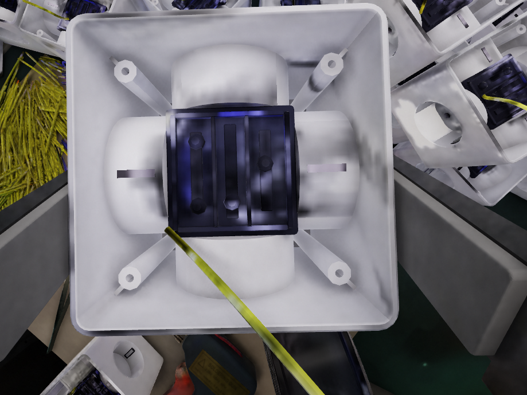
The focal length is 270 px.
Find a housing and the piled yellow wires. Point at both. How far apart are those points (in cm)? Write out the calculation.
Housing: pixel (262, 195), depth ≈ 7.9 cm
Piled yellow wires: pixel (19, 137), depth ≈ 31.2 cm
Gap in the image plane ≈ 26.3 cm
Depth gap = 31.2 − 7.9 = 23.3 cm
Distance = √(gap in the image plane² + depth gap²) = √(26.3² + 23.3²) = 35.1 cm
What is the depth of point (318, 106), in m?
0.11
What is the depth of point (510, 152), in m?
0.18
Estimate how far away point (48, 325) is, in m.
0.32
